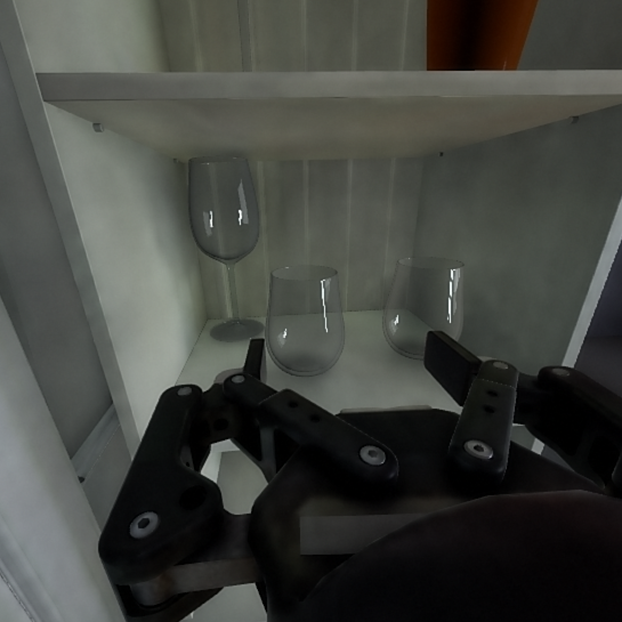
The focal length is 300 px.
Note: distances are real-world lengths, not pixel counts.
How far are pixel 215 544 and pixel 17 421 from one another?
1.273ft

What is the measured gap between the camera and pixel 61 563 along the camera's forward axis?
34.1 cm

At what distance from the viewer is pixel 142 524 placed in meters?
0.06

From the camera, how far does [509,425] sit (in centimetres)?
8.1

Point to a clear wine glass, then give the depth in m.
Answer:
(233, 226), 0.361 m

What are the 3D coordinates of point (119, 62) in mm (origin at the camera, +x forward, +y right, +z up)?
(242, -157, 200)

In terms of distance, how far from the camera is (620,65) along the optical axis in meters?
0.21

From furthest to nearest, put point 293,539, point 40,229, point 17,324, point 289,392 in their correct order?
point 40,229 → point 17,324 → point 289,392 → point 293,539

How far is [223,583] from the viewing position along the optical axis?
0.06 metres

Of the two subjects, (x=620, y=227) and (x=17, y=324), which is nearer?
(x=620, y=227)

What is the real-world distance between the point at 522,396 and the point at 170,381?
29.8 centimetres

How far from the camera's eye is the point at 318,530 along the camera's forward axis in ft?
0.19

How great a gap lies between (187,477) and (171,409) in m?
0.03

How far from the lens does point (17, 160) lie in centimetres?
35.9

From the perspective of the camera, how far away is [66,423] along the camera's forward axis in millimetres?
400

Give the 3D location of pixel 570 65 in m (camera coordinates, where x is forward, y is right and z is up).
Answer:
(0.248, 0.193, 0.184)

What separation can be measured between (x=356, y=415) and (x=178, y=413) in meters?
0.06

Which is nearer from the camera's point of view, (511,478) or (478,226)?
(511,478)

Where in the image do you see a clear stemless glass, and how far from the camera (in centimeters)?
[308,350], 29.7 centimeters
